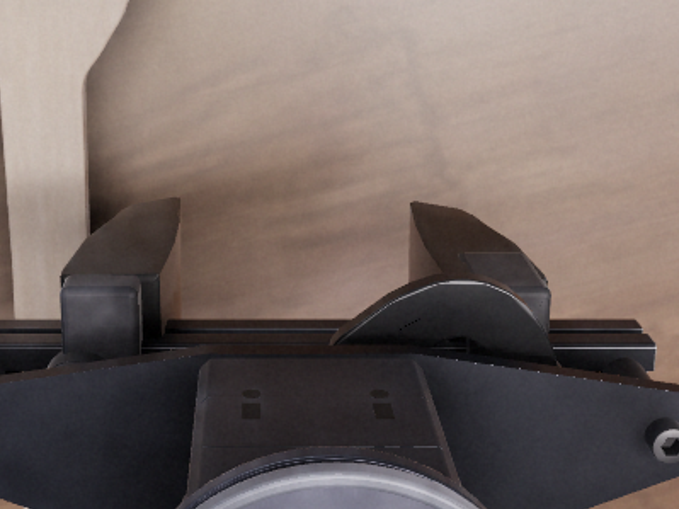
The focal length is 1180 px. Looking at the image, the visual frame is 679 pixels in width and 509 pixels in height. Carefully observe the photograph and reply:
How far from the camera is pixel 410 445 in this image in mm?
127

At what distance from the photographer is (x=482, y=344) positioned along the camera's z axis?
15.8 centimetres

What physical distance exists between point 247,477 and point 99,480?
51 mm

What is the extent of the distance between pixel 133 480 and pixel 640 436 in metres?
0.07

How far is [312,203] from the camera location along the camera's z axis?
0.849ft

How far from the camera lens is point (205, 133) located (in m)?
0.25

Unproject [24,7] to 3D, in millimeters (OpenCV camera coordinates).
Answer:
(-63, -49, 230)

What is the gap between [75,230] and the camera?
0.804 ft

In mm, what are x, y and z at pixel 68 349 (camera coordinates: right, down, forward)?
(-37, 13, 161)

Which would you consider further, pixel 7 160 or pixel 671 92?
pixel 671 92

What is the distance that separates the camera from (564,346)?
0.556 ft

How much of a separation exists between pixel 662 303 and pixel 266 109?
101 mm

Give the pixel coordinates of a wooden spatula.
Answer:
(41, 184)

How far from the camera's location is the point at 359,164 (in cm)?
25.8

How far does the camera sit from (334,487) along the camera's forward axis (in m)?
0.10

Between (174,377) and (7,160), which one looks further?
(7,160)

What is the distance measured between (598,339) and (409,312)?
0.03 m
